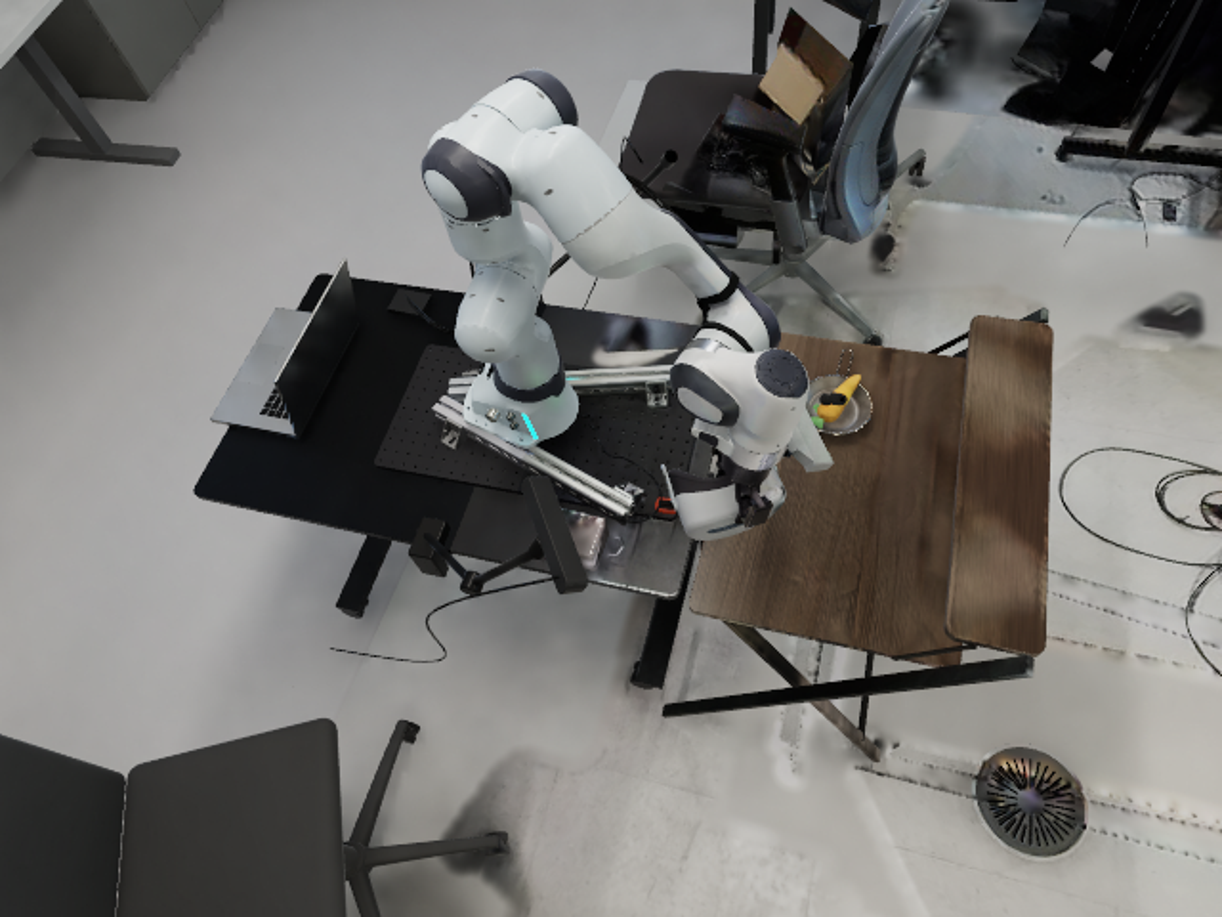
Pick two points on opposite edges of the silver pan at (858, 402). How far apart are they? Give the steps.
Actual span ≈ 10.5 cm
Edges: (830, 433), (870, 396)
Span in pixels = √((870 − 830)² + (433 − 396)²) = 54 px
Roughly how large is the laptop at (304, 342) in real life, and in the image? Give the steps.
Actual span ≈ 38.5 cm
Edges: (253, 429), (349, 269)
Span in pixels = √((349 − 253)² + (429 − 269)²) = 187 px
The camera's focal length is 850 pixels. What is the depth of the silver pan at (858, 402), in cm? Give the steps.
Distance = focal length × actual span ÷ span in pixels = 850 × 10.5 ÷ 54 = 165.3 cm
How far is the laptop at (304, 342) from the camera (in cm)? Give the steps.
Distance = focal length × actual span ÷ span in pixels = 850 × 38.5 ÷ 187 = 175.0 cm
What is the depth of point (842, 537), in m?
1.507
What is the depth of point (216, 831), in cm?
159.3
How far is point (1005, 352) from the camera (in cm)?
151.5
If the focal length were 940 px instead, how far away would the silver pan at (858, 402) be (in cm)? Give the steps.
Distance = focal length × actual span ÷ span in pixels = 940 × 10.5 ÷ 54 = 182.8 cm
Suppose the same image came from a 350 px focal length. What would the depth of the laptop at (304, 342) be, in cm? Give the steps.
Distance = focal length × actual span ÷ span in pixels = 350 × 38.5 ÷ 187 = 72.1 cm
